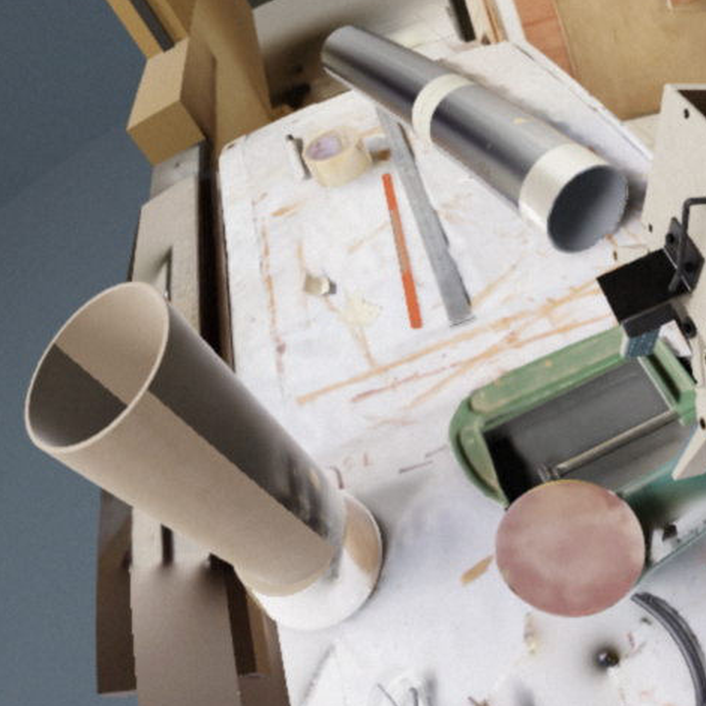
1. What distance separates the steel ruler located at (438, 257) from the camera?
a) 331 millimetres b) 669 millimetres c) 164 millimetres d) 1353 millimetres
b
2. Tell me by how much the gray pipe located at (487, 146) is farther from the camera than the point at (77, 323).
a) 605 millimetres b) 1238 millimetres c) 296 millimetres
c
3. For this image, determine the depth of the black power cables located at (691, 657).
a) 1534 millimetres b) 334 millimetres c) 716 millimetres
b
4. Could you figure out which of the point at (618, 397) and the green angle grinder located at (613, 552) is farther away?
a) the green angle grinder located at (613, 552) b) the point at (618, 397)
b
